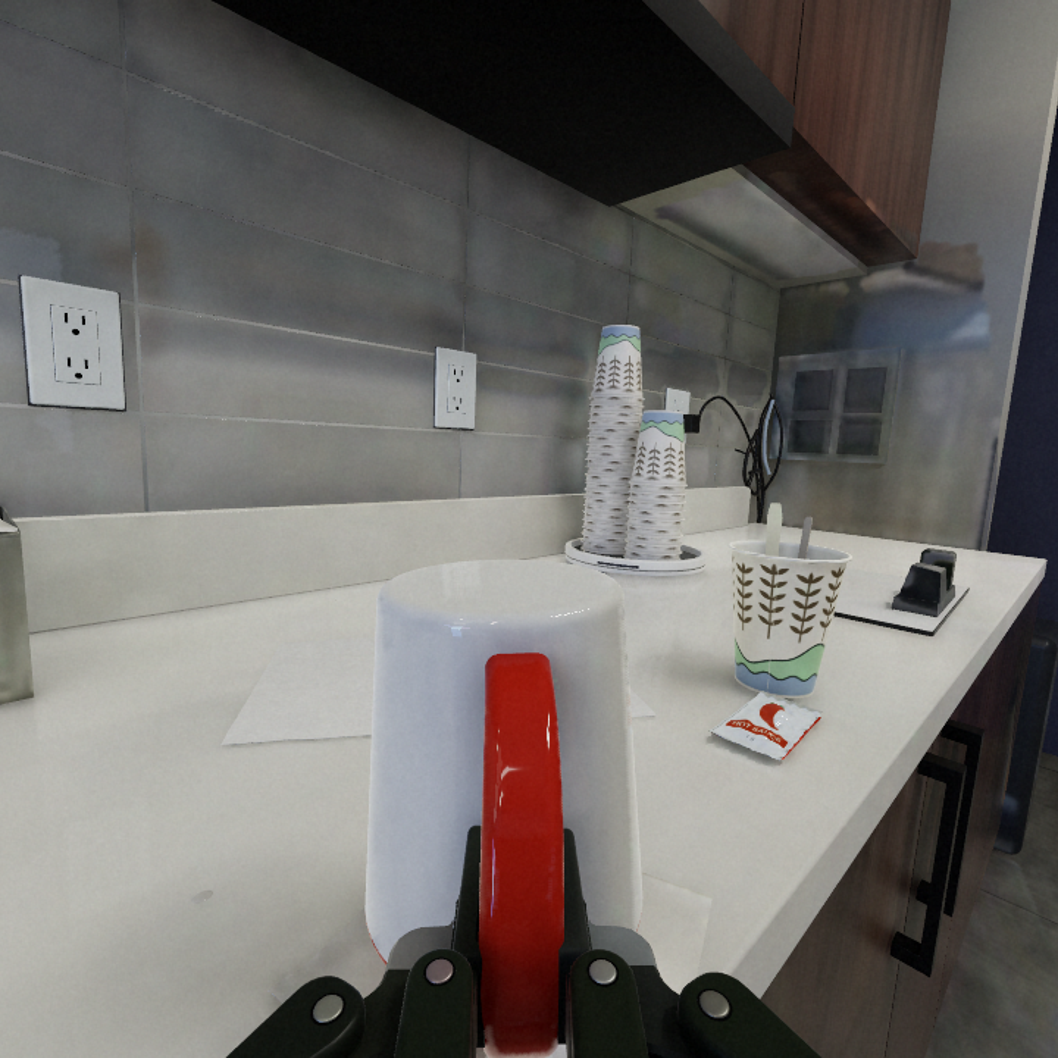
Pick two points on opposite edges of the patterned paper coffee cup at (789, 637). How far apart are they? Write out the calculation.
Physical size ≈ 13.2 cm
Edge pixels: (789, 542), (789, 697)
Apparent size = 697 - 542 = 155 px
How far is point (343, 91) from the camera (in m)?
0.674
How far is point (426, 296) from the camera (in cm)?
78.8
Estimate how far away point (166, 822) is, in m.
0.278
